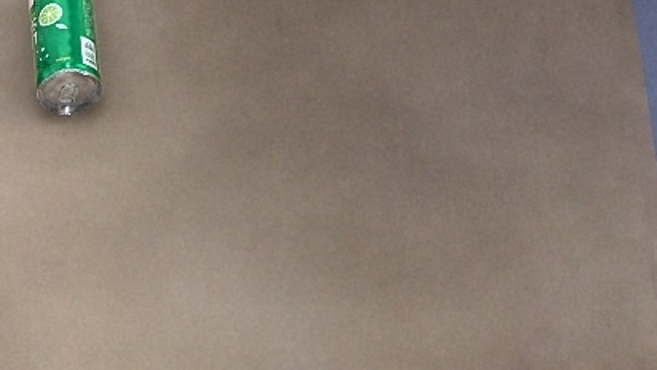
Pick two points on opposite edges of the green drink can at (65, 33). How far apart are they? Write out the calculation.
Physical size ≈ 5.2 cm
Endpoints: (32, 37), (97, 31)
Size in pixels = sqrt((97 - 32)^2 + (37 - 31)^2) = 65 px
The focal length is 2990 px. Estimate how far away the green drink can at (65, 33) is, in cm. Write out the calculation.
Depth = focal length * physical size / size in pixels = 2990 * 5.2 / 65 = 239.2 cm
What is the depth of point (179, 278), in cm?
228.3
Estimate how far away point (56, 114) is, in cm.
239.6
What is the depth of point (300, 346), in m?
2.239
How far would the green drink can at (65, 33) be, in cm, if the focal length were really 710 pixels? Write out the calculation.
Depth = focal length * physical size / size in pixels = 710 * 5.2 / 65 = 56.8 cm
